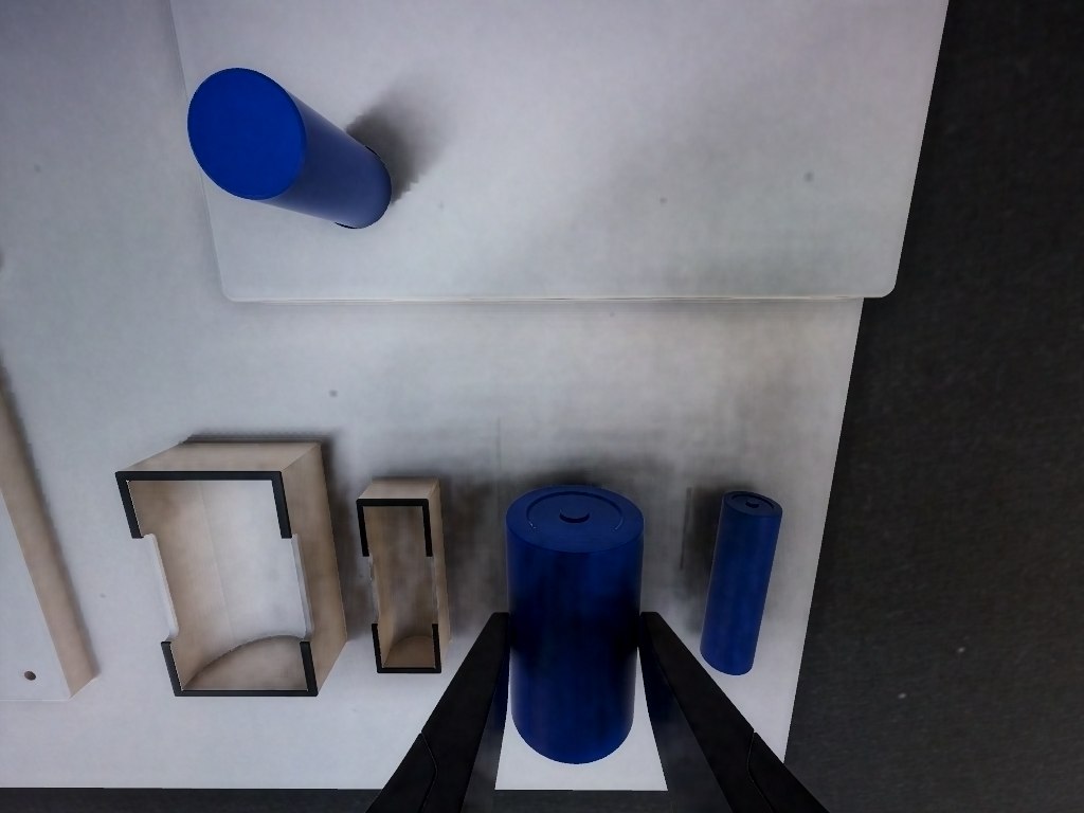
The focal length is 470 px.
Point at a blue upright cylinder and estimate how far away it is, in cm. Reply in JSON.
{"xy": [309, 166], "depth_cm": 6.6}
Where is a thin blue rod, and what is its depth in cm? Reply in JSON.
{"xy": [748, 523], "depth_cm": 11.8}
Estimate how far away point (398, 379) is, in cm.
12.3
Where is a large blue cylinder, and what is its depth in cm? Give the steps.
Position in the image: (555, 599)
Opposite edges: (510, 624), (639, 624)
Size in the image = 639 − 510 = 129 px
True size ≈ 3.0 cm
Depth = focal length × true size ÷ size in the image = 470 × 3.0 ÷ 129 = 10.9 cm
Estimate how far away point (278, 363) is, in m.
0.122
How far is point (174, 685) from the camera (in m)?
0.125
